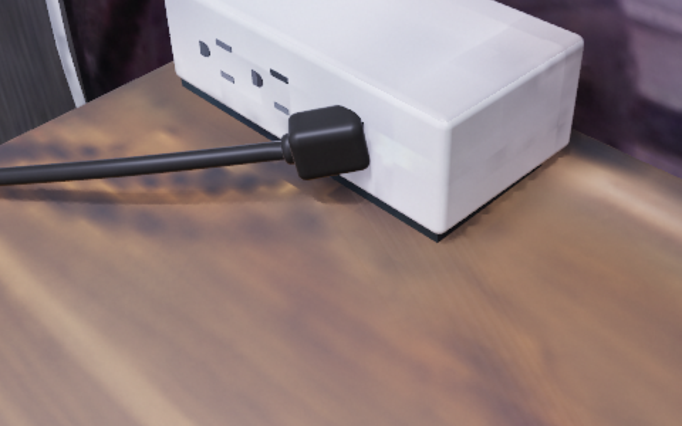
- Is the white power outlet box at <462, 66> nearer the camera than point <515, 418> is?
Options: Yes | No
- No
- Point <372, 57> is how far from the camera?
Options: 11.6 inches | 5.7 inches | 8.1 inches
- 11.6 inches
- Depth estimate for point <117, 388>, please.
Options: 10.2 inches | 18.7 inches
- 10.2 inches
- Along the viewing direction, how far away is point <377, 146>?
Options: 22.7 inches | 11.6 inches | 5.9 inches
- 11.6 inches
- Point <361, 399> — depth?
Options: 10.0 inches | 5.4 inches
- 10.0 inches
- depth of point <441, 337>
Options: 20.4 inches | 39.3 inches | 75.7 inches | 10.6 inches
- 10.6 inches
